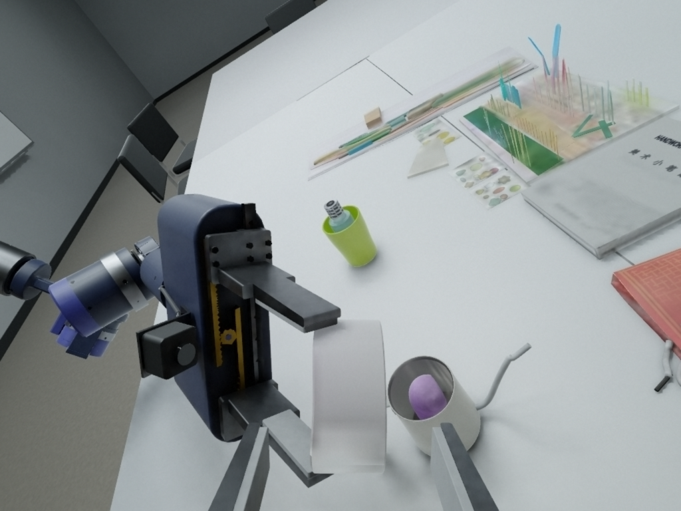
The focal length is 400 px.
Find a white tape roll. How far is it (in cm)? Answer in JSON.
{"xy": [360, 352], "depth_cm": 16.2}
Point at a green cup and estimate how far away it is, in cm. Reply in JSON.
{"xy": [352, 237], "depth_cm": 67.1}
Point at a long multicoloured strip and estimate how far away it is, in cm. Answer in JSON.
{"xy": [336, 152], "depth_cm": 108.2}
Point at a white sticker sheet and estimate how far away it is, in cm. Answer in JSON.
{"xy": [472, 176], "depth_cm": 74.7}
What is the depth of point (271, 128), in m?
1.513
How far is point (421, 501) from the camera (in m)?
0.417
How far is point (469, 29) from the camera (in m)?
1.274
